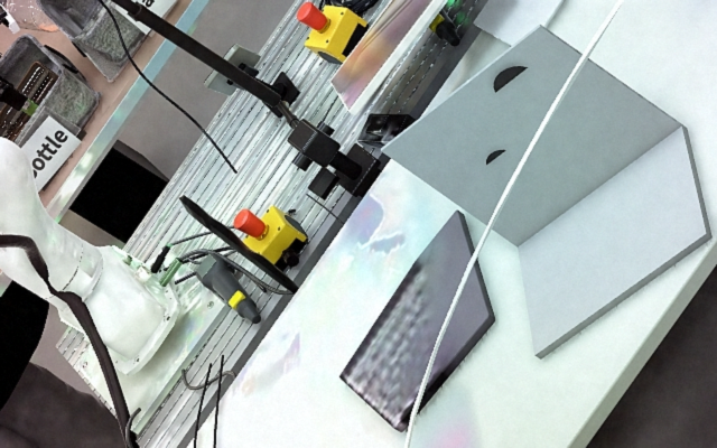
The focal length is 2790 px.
1. Straight-line distance, the bottle sign near column 58, row 141 to the spot at pixel column 659, row 91?
A: 1.3 m
B: 2.1 m
A
2. How much distance separates the camera from the enabling switch near column 244, row 307?
A: 1.1 m
B: 4.2 m
C: 2.1 m
D: 8.4 m
B
3. which one is more distant the spot at pixel column 649, row 345 or the emergency stop button near column 338, row 36
A: the spot at pixel column 649, row 345
B: the emergency stop button near column 338, row 36
B
4. Which would the camera see as farther away: the bottle sign near column 58, row 141 or the spot at pixel column 659, row 91?
A: the spot at pixel column 659, row 91
B: the bottle sign near column 58, row 141
B
5. Please report the distance between the lens and the spot at pixel column 8, row 269.
A: 7.3 m
B: 4.3 m
C: 2.5 m
B
6. Range to the spot at pixel column 295, row 436?
A: 3.9 m
B: 9.1 m
C: 14.0 m
D: 5.9 m
A
7. Quick sanity check: the spot at pixel column 157, row 271 more than 6 m out from the camera?
A: Yes
B: No
B
8. The emergency stop button near column 338, row 36 to the enabling switch near column 244, row 307, how far?
A: 0.2 m
B: 0.9 m
C: 0.5 m
C
